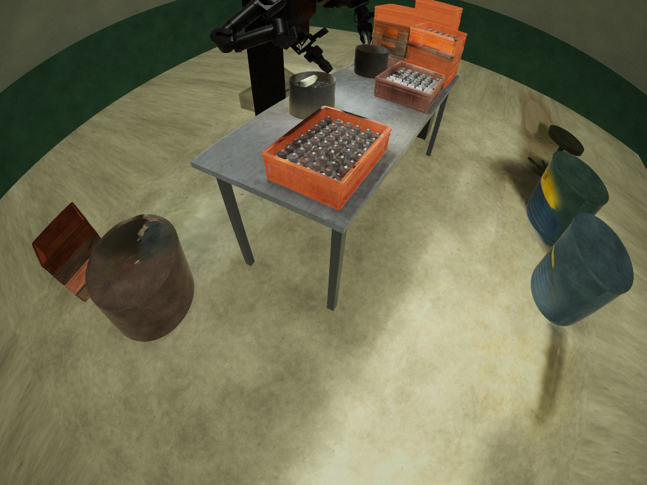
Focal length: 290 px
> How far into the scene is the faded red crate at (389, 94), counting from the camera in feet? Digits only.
4.5
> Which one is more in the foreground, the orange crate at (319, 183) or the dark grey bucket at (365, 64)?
orange crate
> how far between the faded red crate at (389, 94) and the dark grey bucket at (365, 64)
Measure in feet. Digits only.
1.1
